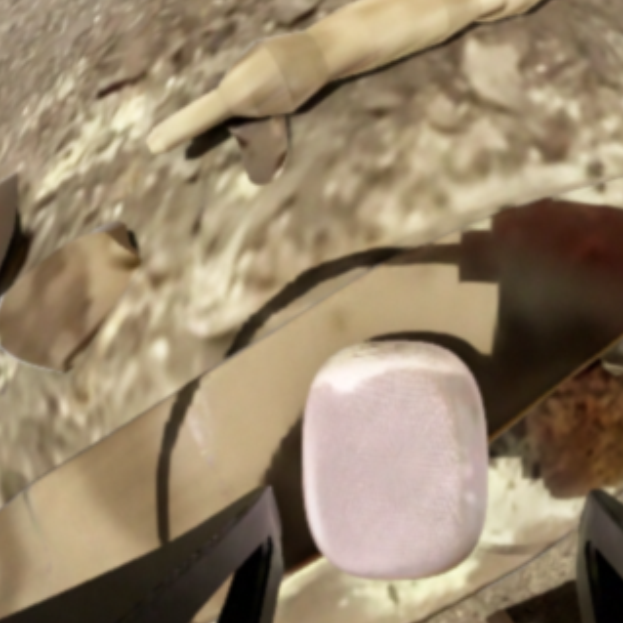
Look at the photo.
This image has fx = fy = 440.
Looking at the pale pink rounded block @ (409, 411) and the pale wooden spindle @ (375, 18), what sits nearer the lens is the pale pink rounded block.
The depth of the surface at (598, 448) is 9.4 inches.
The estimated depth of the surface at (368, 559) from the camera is 3.7 inches.
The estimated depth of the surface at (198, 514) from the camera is 5.1 inches.
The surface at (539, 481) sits 9.5 inches from the camera.
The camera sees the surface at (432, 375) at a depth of 4.1 inches.
